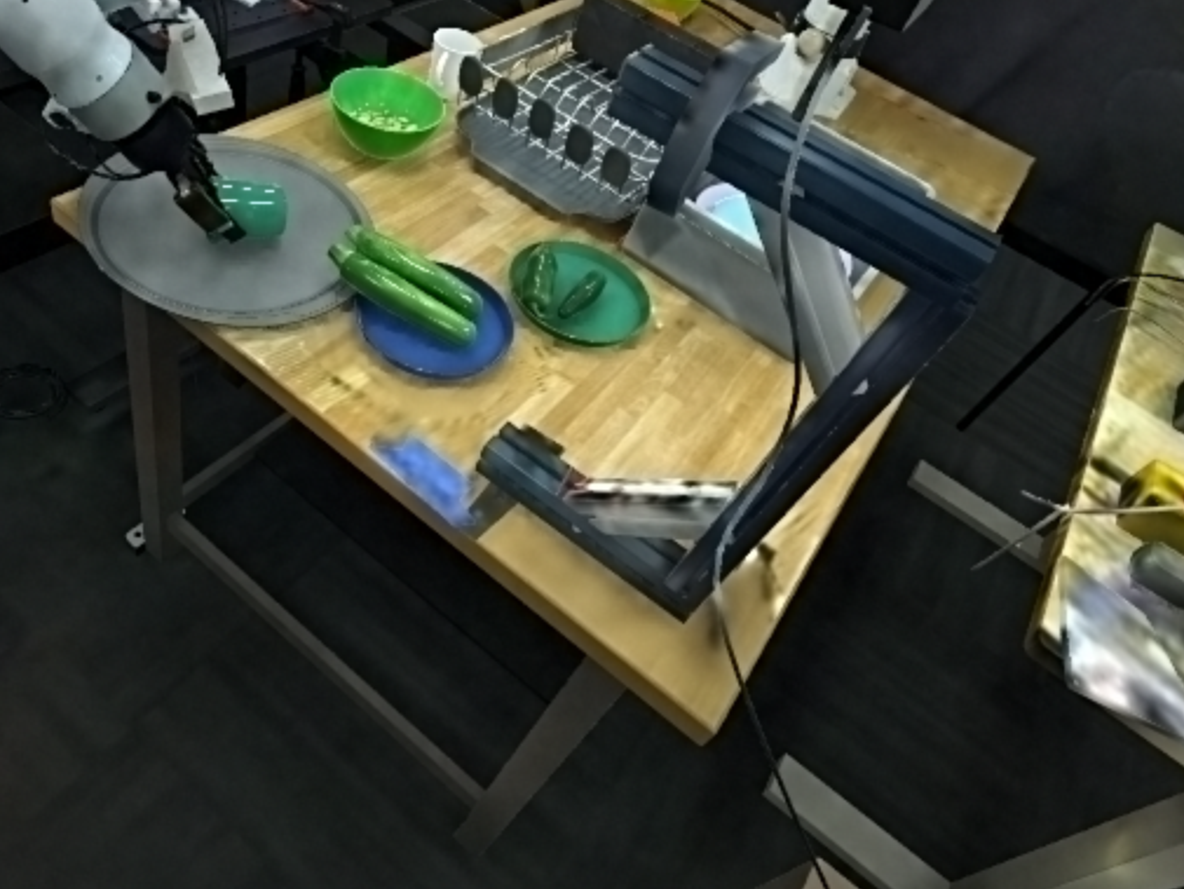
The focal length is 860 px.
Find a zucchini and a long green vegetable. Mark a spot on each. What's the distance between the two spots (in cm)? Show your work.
Zucchini: at (460, 329), depth ~ 94.6 cm
Long green vegetable: at (430, 280), depth ~ 96.7 cm
Offset across the image ~ 6.6 cm
Depth offset = 96.7 - 94.6 = 2.1 cm
Straight-line distance = sqrt(offset across the image**2 + depth offset**2) = sqrt(6.6**2 + 2.1**2) = 6.9 cm
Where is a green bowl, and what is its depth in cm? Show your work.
Location: (392, 92)
Opposite edges: (333, 113), (445, 113)
Size in pixels = 445 - 333 = 112 px
Actual size ~ 16.0 cm
Distance = focal length * actual size / size in pixels = 860 * 16.0 / 112 = 122.9 cm
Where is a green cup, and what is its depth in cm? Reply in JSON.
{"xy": [259, 198], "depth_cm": 96.0}
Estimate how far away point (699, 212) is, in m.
1.06
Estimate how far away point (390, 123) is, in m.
1.23
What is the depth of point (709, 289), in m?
1.11
